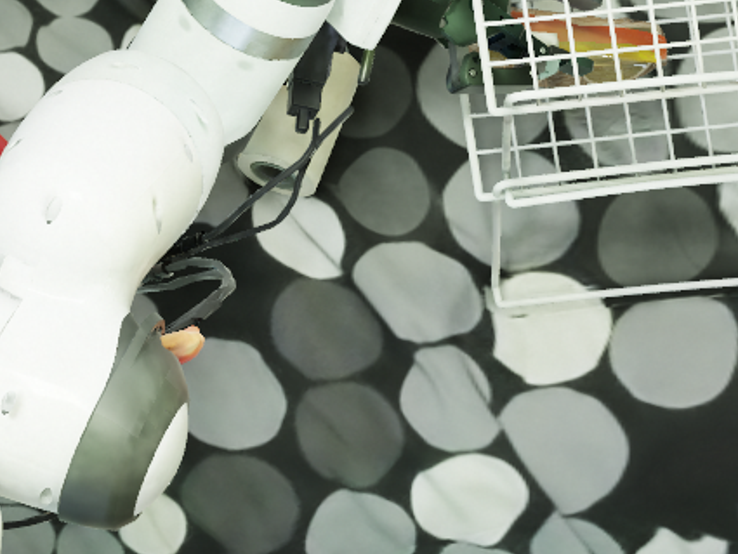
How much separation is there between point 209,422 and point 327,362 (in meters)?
0.097

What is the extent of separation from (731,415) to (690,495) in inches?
2.75

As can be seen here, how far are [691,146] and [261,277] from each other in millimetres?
333

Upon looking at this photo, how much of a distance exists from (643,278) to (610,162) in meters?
0.091

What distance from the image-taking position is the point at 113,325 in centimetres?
187.6

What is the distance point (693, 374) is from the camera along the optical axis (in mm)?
2535

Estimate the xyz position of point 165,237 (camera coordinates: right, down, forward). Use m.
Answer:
(-0.112, -0.022, 1.916)

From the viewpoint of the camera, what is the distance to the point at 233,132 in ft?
7.228

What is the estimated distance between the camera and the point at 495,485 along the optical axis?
2.519m

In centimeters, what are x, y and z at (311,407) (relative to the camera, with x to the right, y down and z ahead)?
(-4.1, 9.4, 249.6)

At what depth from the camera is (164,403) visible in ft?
6.117

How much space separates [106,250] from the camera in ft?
6.140

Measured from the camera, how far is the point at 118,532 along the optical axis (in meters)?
2.485

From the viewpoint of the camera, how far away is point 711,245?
2568 millimetres

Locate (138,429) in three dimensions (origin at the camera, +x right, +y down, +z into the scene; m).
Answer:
(-0.124, 0.082, 1.851)

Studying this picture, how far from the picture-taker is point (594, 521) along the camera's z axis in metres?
2.543
